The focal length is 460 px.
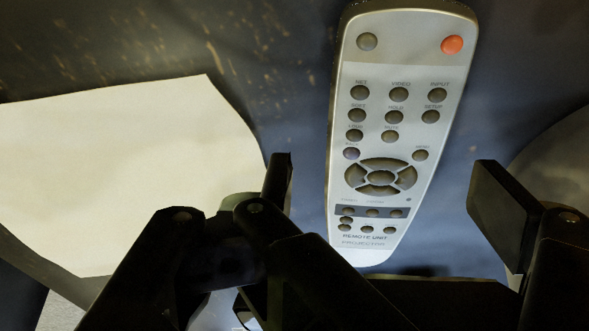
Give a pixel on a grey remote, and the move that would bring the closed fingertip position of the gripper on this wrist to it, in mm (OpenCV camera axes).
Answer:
[389, 115], offset (4, -21, -1)

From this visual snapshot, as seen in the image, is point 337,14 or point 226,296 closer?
point 337,14

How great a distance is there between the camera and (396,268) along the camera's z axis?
0.317 meters

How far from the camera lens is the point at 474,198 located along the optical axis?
6.43 inches

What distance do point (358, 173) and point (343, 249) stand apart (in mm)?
71

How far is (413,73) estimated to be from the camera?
0.522 feet

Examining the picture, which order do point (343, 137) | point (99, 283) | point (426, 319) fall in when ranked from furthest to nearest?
1. point (99, 283)
2. point (343, 137)
3. point (426, 319)

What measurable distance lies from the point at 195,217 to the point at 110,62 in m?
0.094

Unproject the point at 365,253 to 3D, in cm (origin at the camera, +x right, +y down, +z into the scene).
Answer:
(3.9, 4.9, 25.4)

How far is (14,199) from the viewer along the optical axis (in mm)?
249

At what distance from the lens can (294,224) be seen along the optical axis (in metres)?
0.113

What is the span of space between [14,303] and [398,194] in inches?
19.01

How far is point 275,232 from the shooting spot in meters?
0.109

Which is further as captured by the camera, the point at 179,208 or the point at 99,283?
the point at 99,283

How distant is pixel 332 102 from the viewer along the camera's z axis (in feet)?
0.564

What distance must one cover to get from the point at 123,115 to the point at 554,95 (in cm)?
17.9

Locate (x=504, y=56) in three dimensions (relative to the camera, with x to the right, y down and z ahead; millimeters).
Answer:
(79, -41, 171)

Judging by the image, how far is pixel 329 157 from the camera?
0.192m
